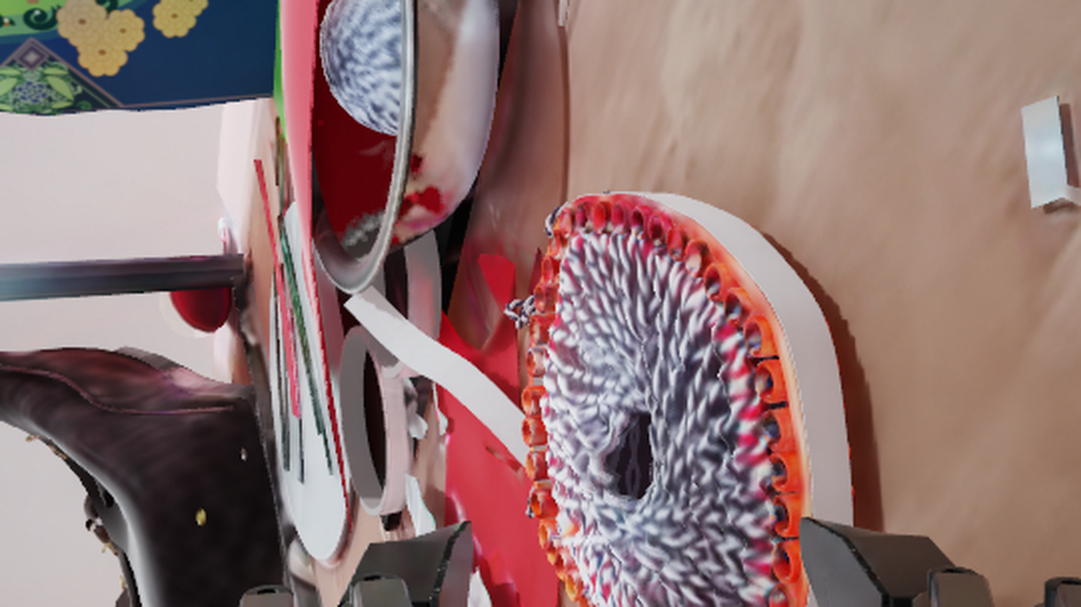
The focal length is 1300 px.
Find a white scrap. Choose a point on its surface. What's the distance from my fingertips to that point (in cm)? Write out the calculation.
Where the fingertips would meet: at (634, 536), depth ≈ 22.9 cm
White scrap: at (1044, 186), depth ≈ 20.6 cm
Ahead = object depth − fingertip depth = 20.6 − 22.9 = -2.3 cm
Right of the fingertips ≈ 6.2 cm
Down from the fingertips ≈ -6.1 cm
Straight-line distance = √(ahead² + right² + down²) = √((-2.3)² + 6.2² + (-6.1)²) = 9.0 cm
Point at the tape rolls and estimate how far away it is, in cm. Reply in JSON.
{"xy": [404, 452], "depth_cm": 52.2}
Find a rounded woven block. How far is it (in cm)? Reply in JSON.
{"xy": [668, 330], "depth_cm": 28.5}
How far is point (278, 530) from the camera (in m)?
0.799
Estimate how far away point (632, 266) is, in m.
0.303
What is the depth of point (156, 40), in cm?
73.3
